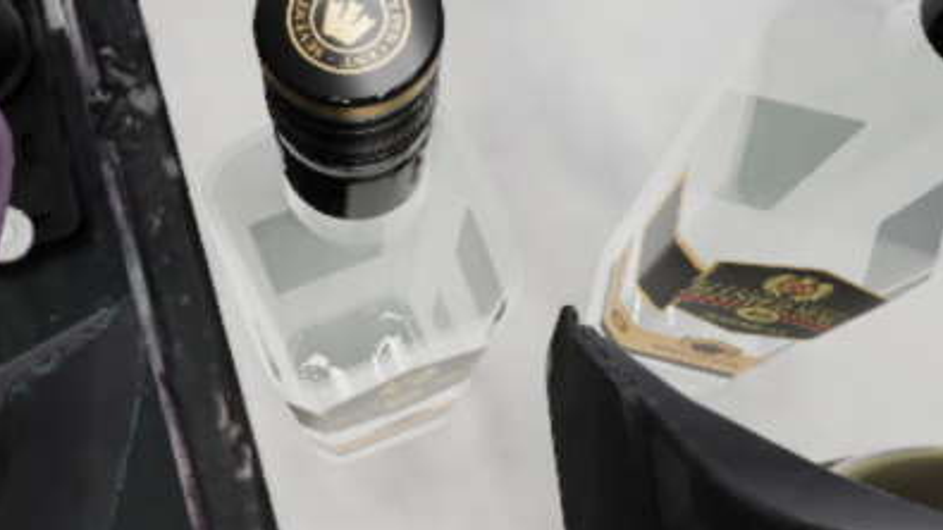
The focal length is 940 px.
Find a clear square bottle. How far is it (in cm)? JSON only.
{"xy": [330, 316], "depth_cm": 20.8}
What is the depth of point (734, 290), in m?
0.277
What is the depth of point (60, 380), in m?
0.115
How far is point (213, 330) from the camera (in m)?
0.431
